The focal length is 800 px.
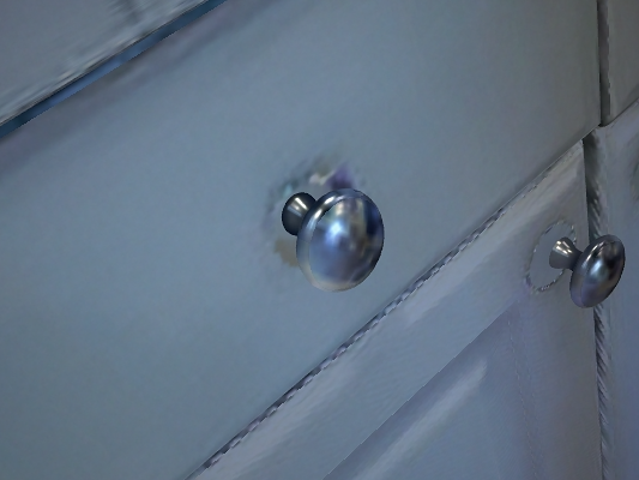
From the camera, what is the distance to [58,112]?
19.2 cm

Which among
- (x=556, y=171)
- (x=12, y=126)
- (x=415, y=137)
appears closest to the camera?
(x=12, y=126)

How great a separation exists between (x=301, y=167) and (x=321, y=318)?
6.2 centimetres

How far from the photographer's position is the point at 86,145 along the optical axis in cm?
20.0

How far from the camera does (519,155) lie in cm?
31.9

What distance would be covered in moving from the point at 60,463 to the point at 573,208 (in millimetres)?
260

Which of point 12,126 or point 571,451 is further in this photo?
point 571,451

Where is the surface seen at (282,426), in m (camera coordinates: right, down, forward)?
(-0.014, 0.072, 0.311)

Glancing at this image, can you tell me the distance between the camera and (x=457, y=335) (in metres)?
0.364

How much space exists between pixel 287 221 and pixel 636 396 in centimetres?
36.8

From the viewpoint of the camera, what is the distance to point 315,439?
1.078 ft

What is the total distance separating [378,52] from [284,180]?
0.049m

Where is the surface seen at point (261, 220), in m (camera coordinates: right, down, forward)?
(-0.018, -0.006, 0.246)

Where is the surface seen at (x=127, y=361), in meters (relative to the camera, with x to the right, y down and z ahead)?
(-0.056, 0.036, 0.236)

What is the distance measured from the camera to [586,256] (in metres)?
0.344

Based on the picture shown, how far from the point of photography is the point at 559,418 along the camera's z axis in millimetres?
473

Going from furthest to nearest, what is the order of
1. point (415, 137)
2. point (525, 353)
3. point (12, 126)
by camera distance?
point (525, 353) > point (415, 137) > point (12, 126)

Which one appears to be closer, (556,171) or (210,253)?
(210,253)

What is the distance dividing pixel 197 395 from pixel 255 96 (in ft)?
0.325

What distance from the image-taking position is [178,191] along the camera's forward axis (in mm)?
222

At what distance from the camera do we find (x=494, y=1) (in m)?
0.272

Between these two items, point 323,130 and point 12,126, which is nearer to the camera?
point 12,126

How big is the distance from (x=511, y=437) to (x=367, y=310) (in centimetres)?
20.3
